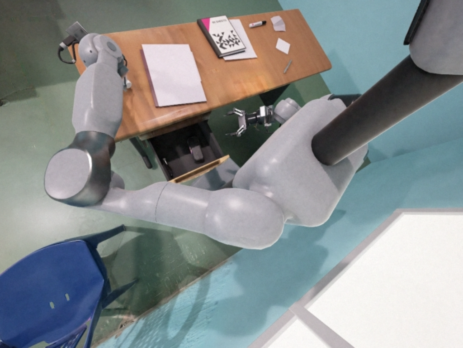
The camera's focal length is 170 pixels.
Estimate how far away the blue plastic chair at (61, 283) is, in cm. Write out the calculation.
Real size ≈ 43.8 cm
Endpoints: (52, 243), (76, 345)
Size in pixels = √((76 − 52)² + (345 − 243)²) = 105 px
Depth = focal length × real size / size in pixels = 170 × 43.8 / 105 = 70.9 cm
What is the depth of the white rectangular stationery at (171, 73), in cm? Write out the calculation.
Real size ≈ 24.2 cm
Endpoints: (148, 80), (196, 66)
Size in pixels = √((196 − 148)² + (80 − 66)²) = 50 px
Depth = focal length × real size / size in pixels = 170 × 24.2 / 50 = 82.3 cm
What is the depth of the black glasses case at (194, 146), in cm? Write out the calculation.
Real size ≈ 15.0 cm
Endpoints: (191, 137), (200, 161)
Size in pixels = √((200 − 191)² + (161 − 137)²) = 26 px
Depth = focal length × real size / size in pixels = 170 × 15.0 / 26 = 98.1 cm
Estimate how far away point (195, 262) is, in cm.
129.7
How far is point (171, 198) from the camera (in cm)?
31.2
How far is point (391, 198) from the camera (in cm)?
101.2
